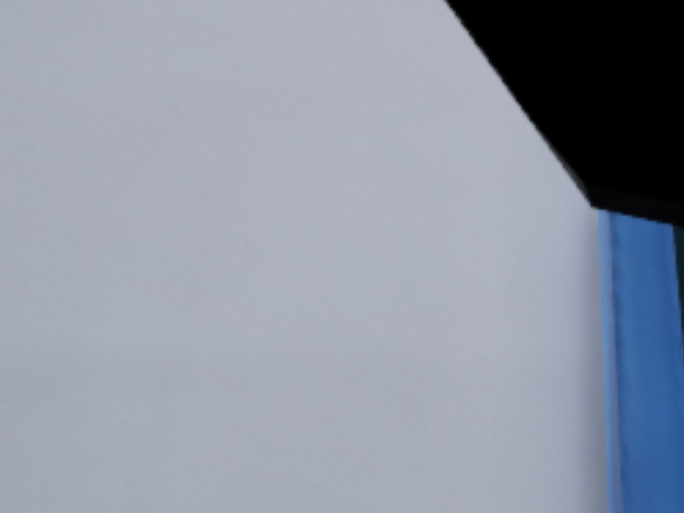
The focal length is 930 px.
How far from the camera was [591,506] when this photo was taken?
0.671ft

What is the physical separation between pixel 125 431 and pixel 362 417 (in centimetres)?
5.7

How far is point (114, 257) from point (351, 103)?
0.08 meters

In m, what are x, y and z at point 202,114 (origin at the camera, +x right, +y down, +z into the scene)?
(-0.040, -0.043, 0.296)

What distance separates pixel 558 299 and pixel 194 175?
112mm

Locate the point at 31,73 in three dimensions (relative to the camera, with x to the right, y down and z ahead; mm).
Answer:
(-94, -57, 316)

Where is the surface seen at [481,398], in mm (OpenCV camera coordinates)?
(34, 35, 225)

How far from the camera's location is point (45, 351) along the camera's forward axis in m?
0.25

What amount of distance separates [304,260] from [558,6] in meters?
0.24

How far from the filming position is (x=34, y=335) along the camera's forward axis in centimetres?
25.5

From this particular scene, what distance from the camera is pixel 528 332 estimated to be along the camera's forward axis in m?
0.23

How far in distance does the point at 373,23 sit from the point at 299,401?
138 millimetres

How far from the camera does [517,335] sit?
0.23 metres

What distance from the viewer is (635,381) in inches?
7.85

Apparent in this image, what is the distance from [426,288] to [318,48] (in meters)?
0.10

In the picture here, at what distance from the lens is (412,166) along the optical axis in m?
0.27

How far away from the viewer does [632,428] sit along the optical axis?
19.3 cm

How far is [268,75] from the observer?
0.30 m
